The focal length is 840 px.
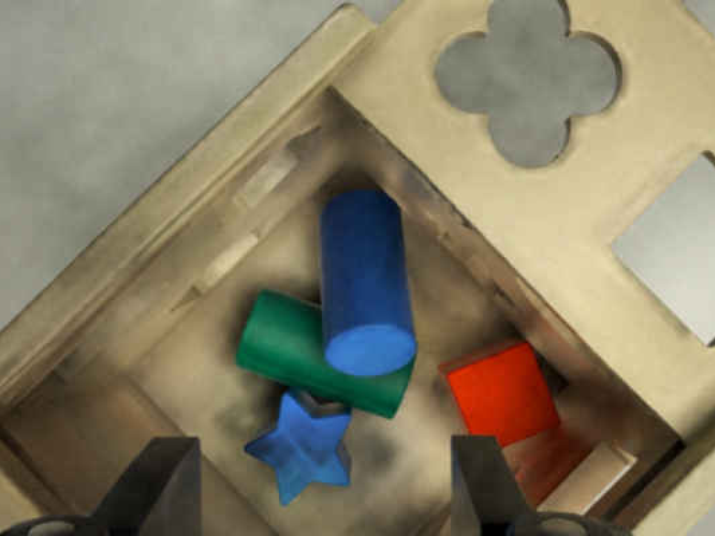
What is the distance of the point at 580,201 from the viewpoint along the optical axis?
200mm

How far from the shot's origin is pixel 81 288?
18.8 cm

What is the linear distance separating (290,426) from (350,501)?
5.5cm

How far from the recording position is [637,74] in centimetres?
20.1

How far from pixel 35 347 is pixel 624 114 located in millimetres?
146

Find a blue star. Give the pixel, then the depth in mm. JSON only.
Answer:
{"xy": [297, 440], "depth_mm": 281}

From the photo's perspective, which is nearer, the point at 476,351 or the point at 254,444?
the point at 254,444

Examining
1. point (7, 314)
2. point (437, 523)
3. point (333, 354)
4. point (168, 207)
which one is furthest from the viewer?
point (7, 314)

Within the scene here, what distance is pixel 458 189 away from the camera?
20.0 centimetres

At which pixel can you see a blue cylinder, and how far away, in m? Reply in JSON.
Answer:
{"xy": [366, 302], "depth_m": 0.270}

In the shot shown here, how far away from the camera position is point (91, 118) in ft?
1.098

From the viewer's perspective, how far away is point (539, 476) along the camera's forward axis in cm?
26.1

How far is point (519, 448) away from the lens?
0.991 ft

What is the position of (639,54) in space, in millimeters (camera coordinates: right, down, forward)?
(68, -51, 201)

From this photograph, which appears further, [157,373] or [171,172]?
[157,373]

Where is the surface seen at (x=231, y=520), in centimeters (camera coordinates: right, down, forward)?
(-4.3, 8.6, 28.7)

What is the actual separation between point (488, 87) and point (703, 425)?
17.7 cm

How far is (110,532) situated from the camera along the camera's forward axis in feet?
0.317

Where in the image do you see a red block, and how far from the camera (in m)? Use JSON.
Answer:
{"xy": [479, 390], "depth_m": 0.282}

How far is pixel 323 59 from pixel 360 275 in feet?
0.332
